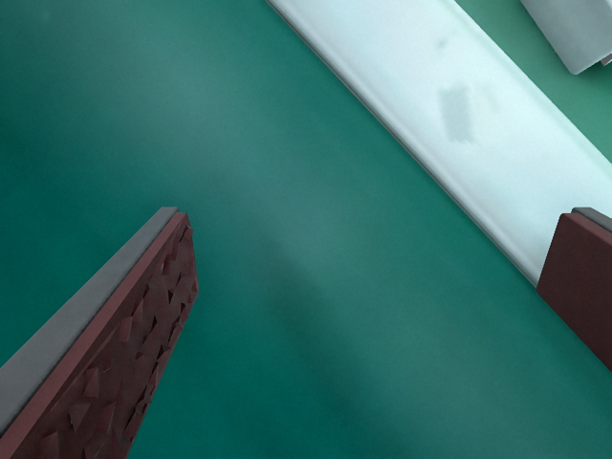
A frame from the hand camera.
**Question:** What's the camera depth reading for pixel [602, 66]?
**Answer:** 11.8 centimetres

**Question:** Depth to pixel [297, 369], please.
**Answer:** 12.5 centimetres

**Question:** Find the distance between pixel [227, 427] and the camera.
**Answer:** 12.7 centimetres

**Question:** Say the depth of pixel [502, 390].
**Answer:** 11.9 centimetres

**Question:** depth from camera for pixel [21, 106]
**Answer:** 13.0 centimetres

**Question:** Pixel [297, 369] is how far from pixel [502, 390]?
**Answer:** 6.6 centimetres

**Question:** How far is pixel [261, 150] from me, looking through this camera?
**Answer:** 12.4 centimetres

